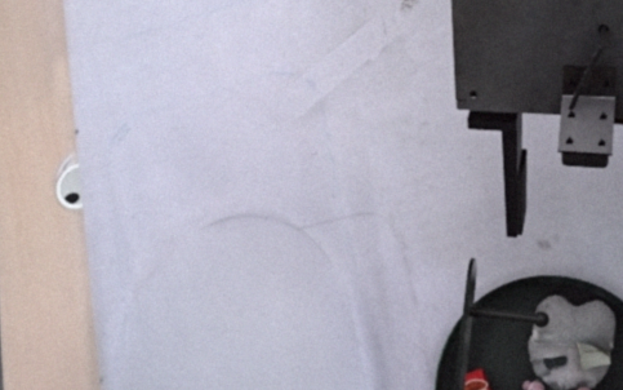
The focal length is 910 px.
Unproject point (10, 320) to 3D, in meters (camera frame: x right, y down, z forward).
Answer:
(-0.235, 0.098, 0.755)

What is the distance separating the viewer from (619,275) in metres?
0.616

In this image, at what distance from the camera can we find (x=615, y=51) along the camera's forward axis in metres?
0.440

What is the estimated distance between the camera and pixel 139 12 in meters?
0.777

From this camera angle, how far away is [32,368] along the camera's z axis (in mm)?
739

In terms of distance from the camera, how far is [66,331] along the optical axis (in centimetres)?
74.0

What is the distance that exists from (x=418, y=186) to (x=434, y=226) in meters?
0.033

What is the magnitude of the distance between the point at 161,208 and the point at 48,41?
0.207 metres

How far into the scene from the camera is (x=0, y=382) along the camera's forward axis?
4.673 feet

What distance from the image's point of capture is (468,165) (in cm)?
66.5

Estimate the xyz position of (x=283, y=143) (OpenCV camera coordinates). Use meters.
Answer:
(-0.021, -0.040, 0.710)

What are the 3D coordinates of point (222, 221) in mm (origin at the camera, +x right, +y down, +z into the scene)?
(-67, 19, 707)

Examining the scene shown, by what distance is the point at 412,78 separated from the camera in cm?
69.5

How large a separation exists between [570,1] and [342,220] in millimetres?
293

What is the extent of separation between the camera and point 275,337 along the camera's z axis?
67.2cm

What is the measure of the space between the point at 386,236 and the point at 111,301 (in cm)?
21.5
